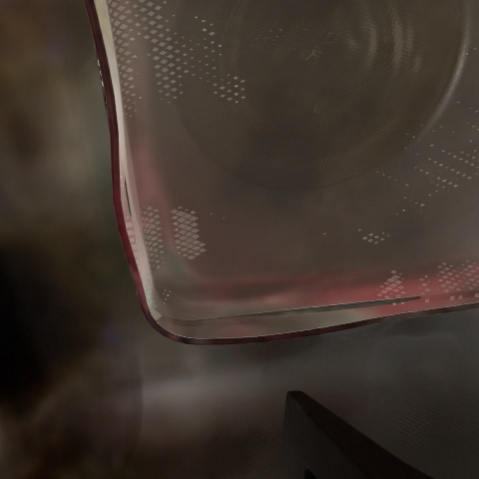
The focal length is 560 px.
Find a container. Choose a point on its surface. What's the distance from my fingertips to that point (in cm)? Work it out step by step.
Where the fingertips would meet: pixel (139, 421), depth ≈ 11.2 cm
Container: pixel (341, 305), depth ≈ 27.0 cm
Ahead = object depth - fingertip depth = 27.0 - 11.2 = 15.8 cm
Right of the fingertips ≈ 9.2 cm
Down from the fingertips ≈ -0.4 cm
Distance = √(ahead² + right² + down²) = √(15.8² + 9.2² + (-0.4)²) = 18.3 cm
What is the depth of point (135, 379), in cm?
32.5
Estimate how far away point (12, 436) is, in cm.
29.3
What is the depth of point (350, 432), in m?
0.088
